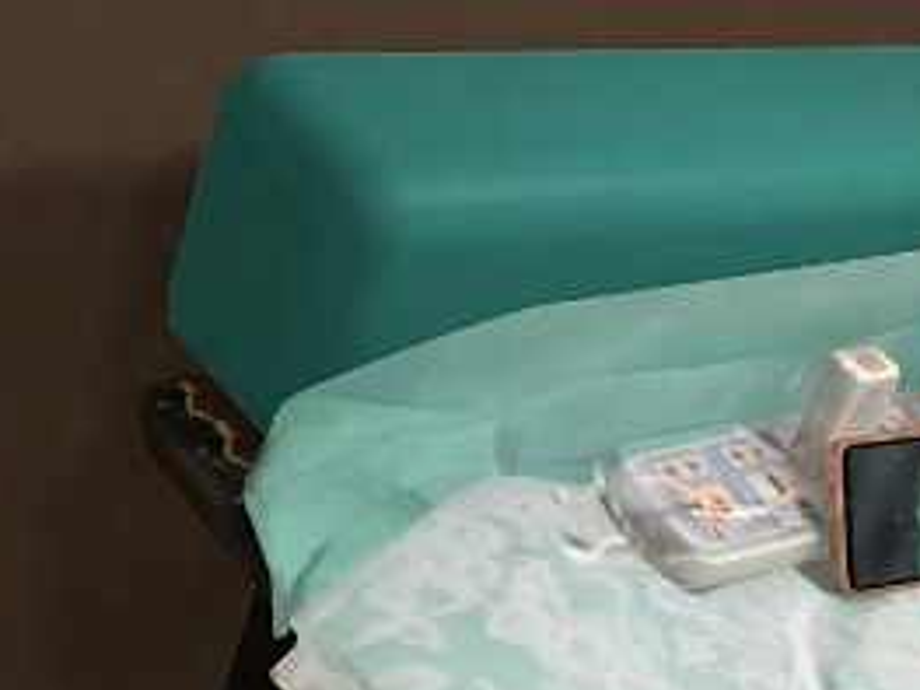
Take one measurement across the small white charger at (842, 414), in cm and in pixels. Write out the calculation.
Real size ≈ 6.9 cm
Endpoints: (815, 483), (871, 346)
Size in pixels = √((871 − 815)² + (483 − 346)²) = 148 px
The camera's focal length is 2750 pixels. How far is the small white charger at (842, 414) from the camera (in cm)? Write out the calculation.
Depth = focal length × real size / size in pixels = 2750 × 6.9 / 148 = 128.2 cm
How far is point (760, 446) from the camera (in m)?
1.318
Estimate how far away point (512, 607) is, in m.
1.152
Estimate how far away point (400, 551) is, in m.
1.153
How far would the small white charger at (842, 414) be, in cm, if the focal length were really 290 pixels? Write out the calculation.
Depth = focal length × real size / size in pixels = 290 × 6.9 / 148 = 13.5 cm
